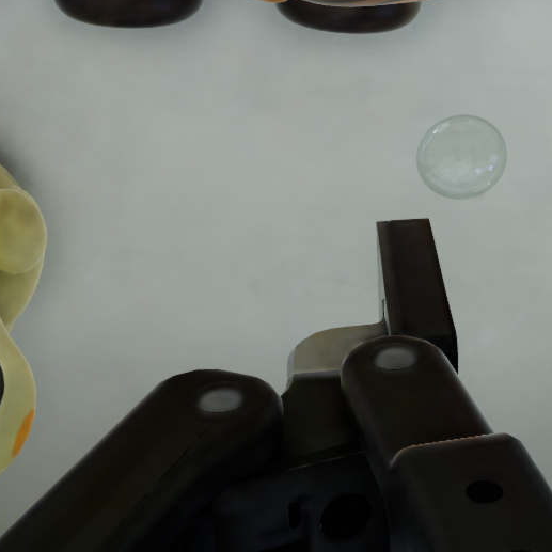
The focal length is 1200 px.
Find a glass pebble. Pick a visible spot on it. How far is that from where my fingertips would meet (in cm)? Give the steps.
Where the fingertips would meet: pixel (530, 278), depth ≈ 17.3 cm
Glass pebble: pixel (462, 142), depth ≈ 25.4 cm
Forward = object depth − fingertip depth = 25.4 − 17.3 = 8.1 cm
Right of the fingertips ≈ -0.2 cm
Down from the fingertips ≈ -2.0 cm
Distance = √(forward² + right² + down²) = √(8.1² + (-0.2)² + (-2.0)²) = 8.3 cm
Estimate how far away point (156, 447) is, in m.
0.112
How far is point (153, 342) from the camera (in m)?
0.276
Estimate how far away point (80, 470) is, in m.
0.109
